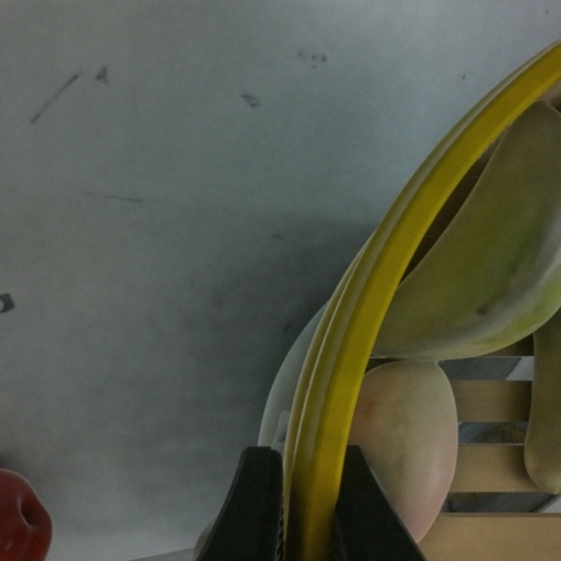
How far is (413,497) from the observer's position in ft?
0.305

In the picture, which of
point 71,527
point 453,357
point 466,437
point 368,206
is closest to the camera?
point 453,357

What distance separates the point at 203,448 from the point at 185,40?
22.5 cm

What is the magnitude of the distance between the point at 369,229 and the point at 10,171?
0.531ft

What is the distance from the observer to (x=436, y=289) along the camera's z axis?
0.102 meters

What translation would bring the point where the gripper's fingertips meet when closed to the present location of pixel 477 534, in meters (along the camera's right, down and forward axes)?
(0.037, 0.014, 0.016)

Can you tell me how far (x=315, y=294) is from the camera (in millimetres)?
285

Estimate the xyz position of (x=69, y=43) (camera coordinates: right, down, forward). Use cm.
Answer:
(-6.8, -7.6, 17.7)

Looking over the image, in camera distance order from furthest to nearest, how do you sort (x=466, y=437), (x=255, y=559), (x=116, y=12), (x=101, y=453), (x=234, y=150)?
(x=466, y=437) → (x=101, y=453) → (x=234, y=150) → (x=116, y=12) → (x=255, y=559)

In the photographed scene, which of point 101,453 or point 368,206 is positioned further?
point 101,453

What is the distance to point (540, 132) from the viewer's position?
0.320 ft

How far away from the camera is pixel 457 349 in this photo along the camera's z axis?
0.101 m

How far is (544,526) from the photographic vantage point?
0.375 feet

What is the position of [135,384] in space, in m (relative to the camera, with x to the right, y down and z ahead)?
(-0.072, 0.052, 0.272)

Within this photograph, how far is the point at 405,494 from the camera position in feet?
0.305

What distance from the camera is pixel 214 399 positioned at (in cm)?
30.1

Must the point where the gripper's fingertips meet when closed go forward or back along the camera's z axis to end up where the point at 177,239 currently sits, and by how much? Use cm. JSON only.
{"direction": "forward", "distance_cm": 13.6}

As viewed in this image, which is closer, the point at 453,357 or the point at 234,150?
the point at 453,357

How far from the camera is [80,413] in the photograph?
26.9 cm

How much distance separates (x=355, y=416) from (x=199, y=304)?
165 mm

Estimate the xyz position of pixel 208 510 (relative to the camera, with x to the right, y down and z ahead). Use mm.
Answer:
(-47, 151, 361)

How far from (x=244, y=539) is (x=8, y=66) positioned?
166 millimetres

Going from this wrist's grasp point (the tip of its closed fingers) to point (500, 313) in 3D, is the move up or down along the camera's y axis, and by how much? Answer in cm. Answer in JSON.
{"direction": "up", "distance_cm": 3.3}

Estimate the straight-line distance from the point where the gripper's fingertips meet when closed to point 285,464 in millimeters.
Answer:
32

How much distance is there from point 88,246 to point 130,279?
2.4 cm

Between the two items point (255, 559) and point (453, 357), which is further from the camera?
point (453, 357)
